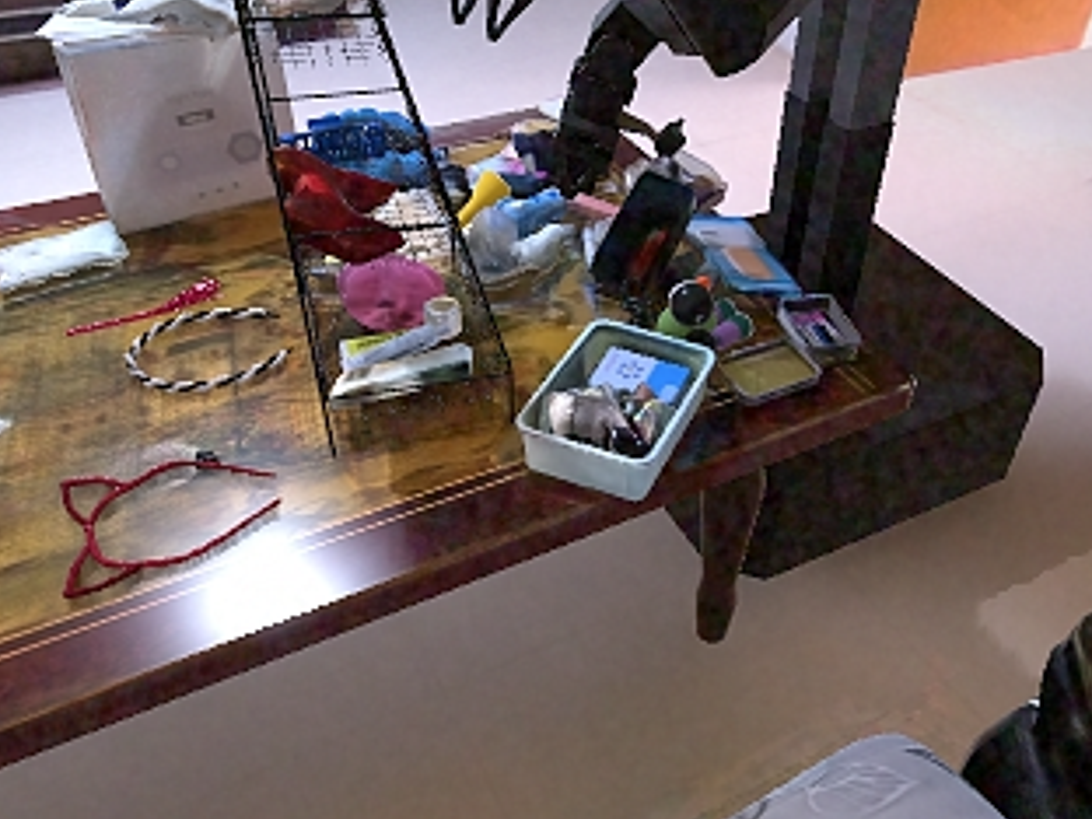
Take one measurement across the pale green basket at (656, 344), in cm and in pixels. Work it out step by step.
True size: about 14.5 cm
Edges: (543, 382), (685, 430)
Size in the image = sqrt((685 - 543)^2 + (430 - 382)^2) = 150 px
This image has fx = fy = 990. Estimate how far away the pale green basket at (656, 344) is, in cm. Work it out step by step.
Distance = focal length * true size / size in the image = 990 * 14.5 / 150 = 95.7 cm
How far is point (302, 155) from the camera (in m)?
0.876
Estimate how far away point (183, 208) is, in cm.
122.1
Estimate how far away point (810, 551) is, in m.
1.465
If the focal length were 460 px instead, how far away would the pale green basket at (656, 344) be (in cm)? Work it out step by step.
Distance = focal length * true size / size in the image = 460 * 14.5 / 150 = 44.5 cm
